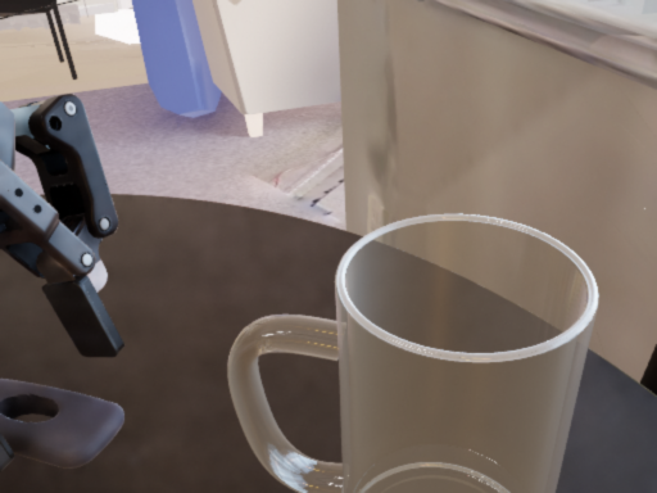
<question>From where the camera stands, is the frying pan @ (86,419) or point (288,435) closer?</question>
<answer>The frying pan @ (86,419) is closest.</answer>
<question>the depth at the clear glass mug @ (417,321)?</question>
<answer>The camera is 27.1 cm from the clear glass mug @ (417,321).</answer>
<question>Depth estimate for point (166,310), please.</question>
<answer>About 45.9 cm.</answer>
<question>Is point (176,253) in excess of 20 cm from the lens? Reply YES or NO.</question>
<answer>YES.</answer>
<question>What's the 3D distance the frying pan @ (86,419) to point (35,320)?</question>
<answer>My estimate is 24.4 cm.</answer>
